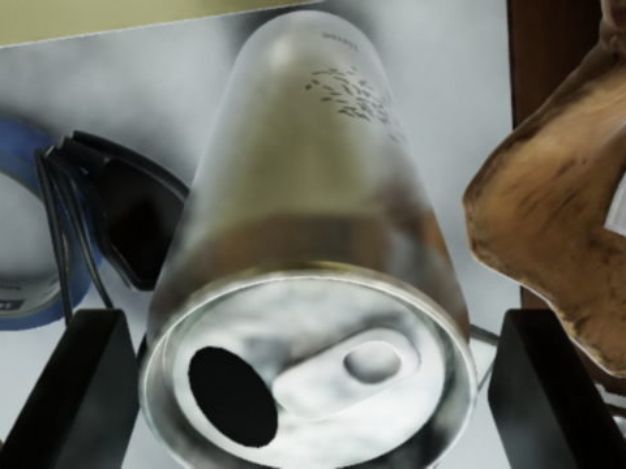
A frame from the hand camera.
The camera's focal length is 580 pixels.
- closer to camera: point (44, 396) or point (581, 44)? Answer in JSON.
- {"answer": "point (44, 396)"}
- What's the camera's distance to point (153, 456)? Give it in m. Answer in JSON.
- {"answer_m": 0.343}
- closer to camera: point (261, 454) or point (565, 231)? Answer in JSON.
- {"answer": "point (261, 454)"}
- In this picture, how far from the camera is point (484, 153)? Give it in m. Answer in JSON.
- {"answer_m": 0.238}
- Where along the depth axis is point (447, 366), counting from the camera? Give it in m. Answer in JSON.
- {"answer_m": 0.095}
